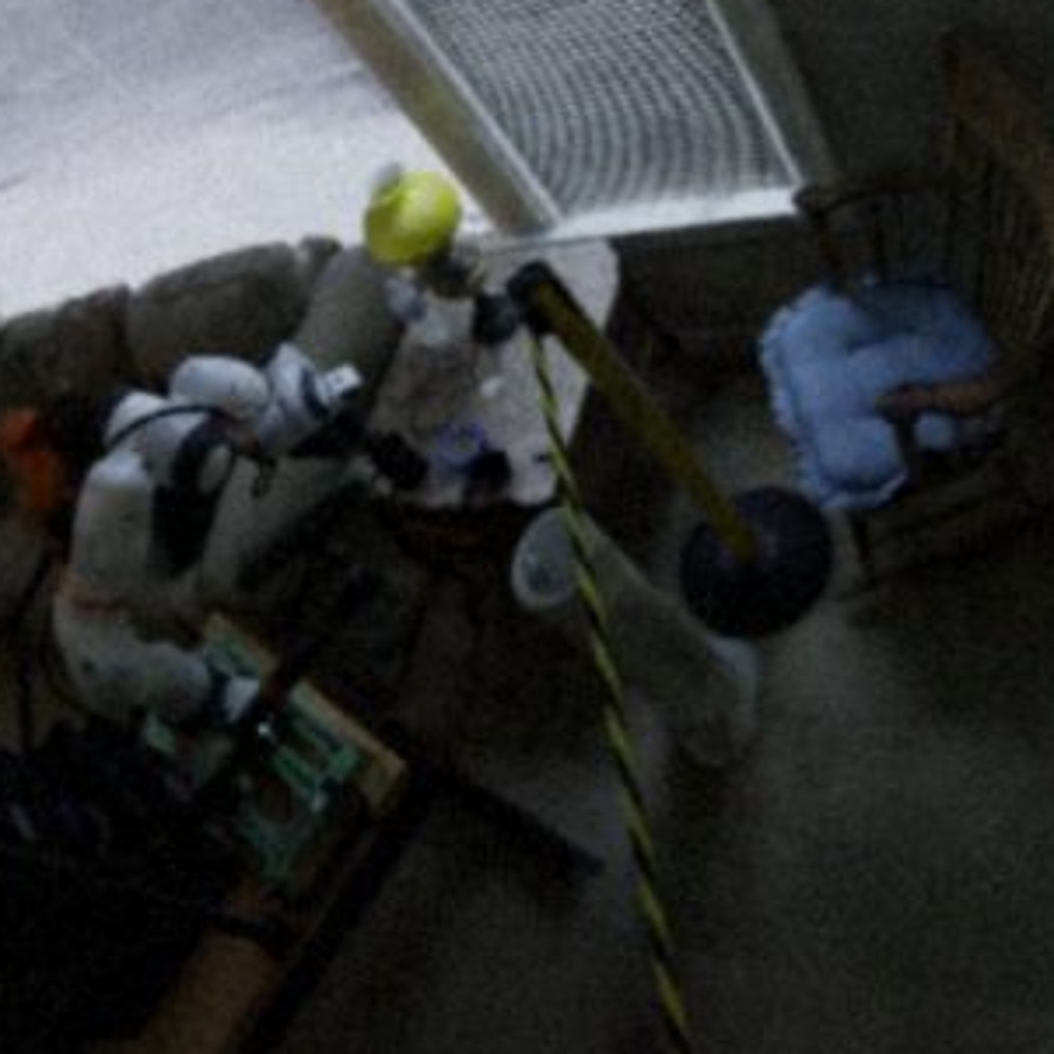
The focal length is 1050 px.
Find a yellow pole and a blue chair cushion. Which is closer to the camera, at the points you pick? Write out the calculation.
Yellow pole: at (751, 551), depth ≈ 220.5 cm
Blue chair cushion: at (929, 330), depth ≈ 185.6 cm
Comparison: 185.6 < 220.5
Closer: blue chair cushion
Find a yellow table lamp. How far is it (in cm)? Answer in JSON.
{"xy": [421, 201], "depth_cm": 187.3}
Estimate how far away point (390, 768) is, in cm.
158.7
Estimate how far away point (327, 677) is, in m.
2.430
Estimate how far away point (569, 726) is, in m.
2.312
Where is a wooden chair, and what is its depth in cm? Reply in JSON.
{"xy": [1017, 134], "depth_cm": 147.1}
